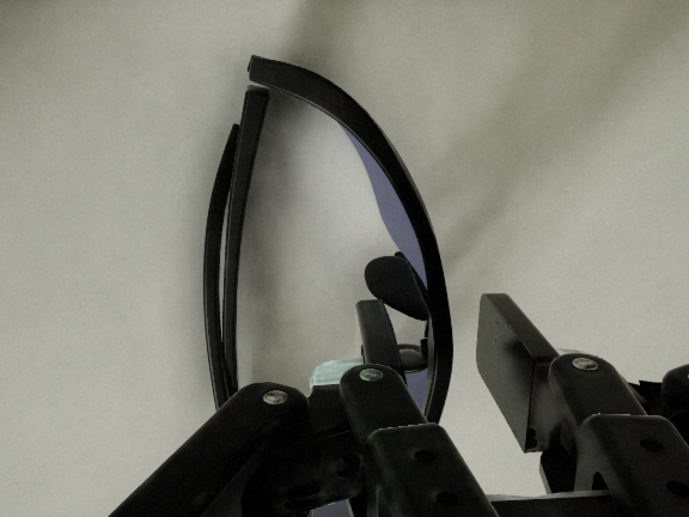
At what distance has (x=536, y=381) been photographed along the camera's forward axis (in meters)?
0.133

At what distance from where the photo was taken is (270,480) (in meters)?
0.114

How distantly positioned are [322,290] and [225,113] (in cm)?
5.7

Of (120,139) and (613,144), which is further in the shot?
(613,144)

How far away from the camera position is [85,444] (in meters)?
0.159

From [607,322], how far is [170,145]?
0.587ft

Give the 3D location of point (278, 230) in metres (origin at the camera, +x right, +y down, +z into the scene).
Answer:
(-0.017, -0.007, 0.169)

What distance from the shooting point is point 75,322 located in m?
0.149

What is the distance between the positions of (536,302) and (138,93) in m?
0.150

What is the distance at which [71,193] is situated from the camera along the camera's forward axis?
0.140 metres

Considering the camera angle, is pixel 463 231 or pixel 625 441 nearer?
pixel 625 441

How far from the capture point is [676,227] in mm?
253

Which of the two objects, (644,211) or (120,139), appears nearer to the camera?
(120,139)

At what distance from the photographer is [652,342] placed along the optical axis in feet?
0.881

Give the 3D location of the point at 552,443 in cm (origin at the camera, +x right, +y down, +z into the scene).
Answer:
(4.3, 3.9, 13.9)

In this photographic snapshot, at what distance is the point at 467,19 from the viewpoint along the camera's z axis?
0.179 metres

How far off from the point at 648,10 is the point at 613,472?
0.172 m

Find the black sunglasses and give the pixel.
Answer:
(402, 214)
